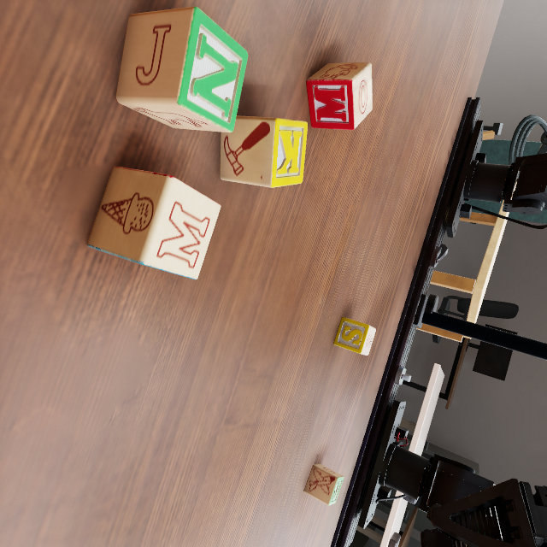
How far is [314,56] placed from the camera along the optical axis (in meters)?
0.240

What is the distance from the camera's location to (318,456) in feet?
1.478

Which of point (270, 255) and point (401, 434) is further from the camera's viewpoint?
point (401, 434)

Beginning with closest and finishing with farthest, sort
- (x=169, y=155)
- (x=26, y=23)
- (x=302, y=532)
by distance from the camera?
1. (x=26, y=23)
2. (x=169, y=155)
3. (x=302, y=532)

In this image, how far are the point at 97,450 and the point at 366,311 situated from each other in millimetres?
361

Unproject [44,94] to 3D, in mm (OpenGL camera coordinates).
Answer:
(-68, 53, -118)

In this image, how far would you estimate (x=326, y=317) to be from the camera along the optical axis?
367 mm

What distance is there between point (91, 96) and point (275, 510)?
0.376 meters

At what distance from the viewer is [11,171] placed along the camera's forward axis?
0.115m

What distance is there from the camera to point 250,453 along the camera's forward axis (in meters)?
0.297

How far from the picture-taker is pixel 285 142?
0.179m

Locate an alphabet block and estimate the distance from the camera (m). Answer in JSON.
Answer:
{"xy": [275, 138], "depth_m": 0.172}

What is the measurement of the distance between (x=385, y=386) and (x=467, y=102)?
1.714ft

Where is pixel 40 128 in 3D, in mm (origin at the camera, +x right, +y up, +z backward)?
(-70, 43, -119)

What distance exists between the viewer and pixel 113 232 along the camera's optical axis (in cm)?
13.5

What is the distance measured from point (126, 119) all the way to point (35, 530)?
0.158m

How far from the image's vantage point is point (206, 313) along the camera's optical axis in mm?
210

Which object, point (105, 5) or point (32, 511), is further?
point (32, 511)
